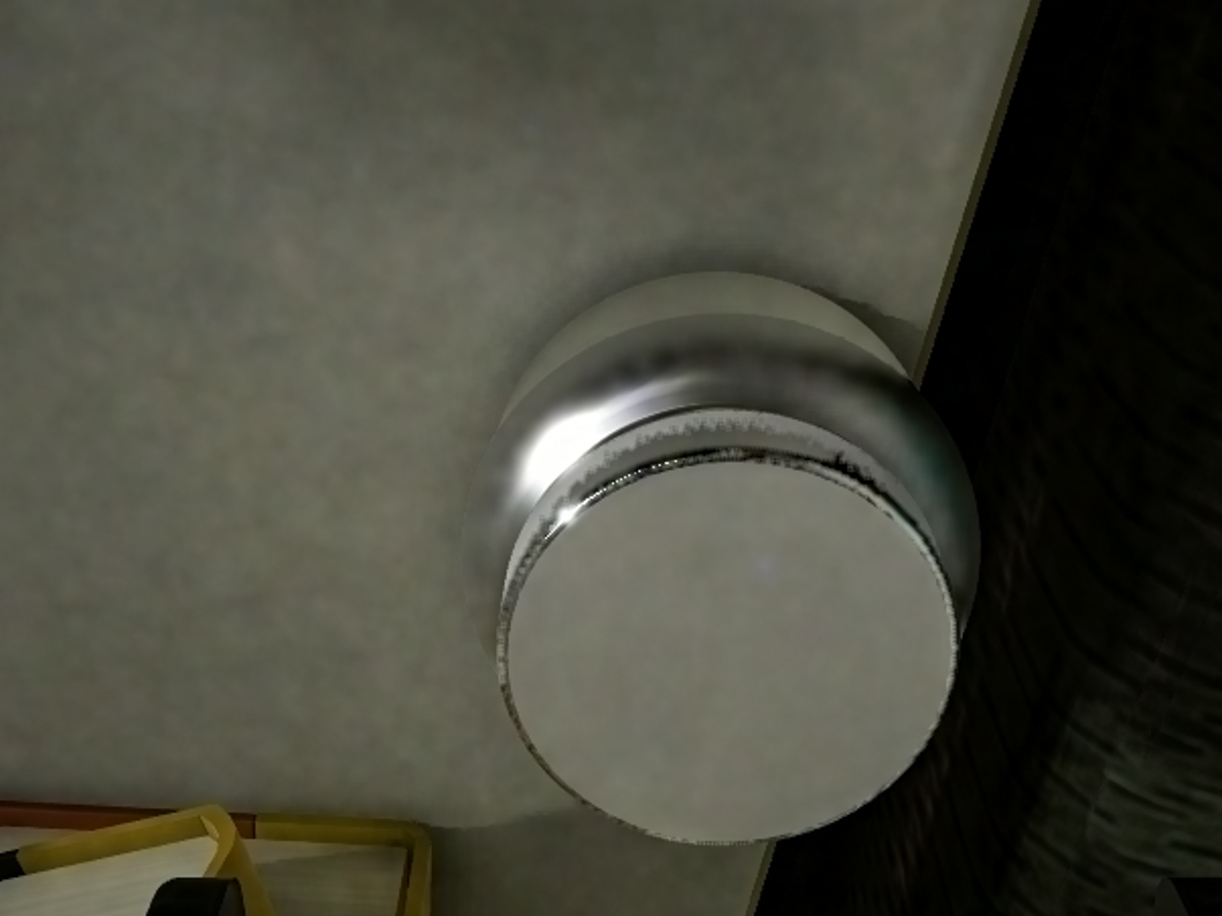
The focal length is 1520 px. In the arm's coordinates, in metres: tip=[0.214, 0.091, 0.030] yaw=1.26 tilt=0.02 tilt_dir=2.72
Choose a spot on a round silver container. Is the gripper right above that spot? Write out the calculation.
Round silver container: pixel (732, 651)
Going straight down, the gripper lands at: (683, 619)
Error right in the image ≈ 0.006 m
Error up in the image ≈ -0.005 m
Image right, in the arm's axes = (cos(yaw), sin(yaw)) = (cos(1.26), sin(1.26)) = (0.306, 0.952)
Image up, in the arm's axes = (-sin(yaw), cos(yaw)) = (-0.952, 0.306)
Move = error right · image right + error up · image up = 0.006 · (0.306, 0.952) + (-0.005) · (-0.952, 0.306) = (0.007, 0.004) m
Target = tip + move = (0.214, 0.091) + (0.007, 0.004) = (0.221, 0.095) m
Distance to move = √(0.007² + 0.004²) = 0.008 m
Lined up (within 0.02 m)? 0.008 < 0.02, so yes
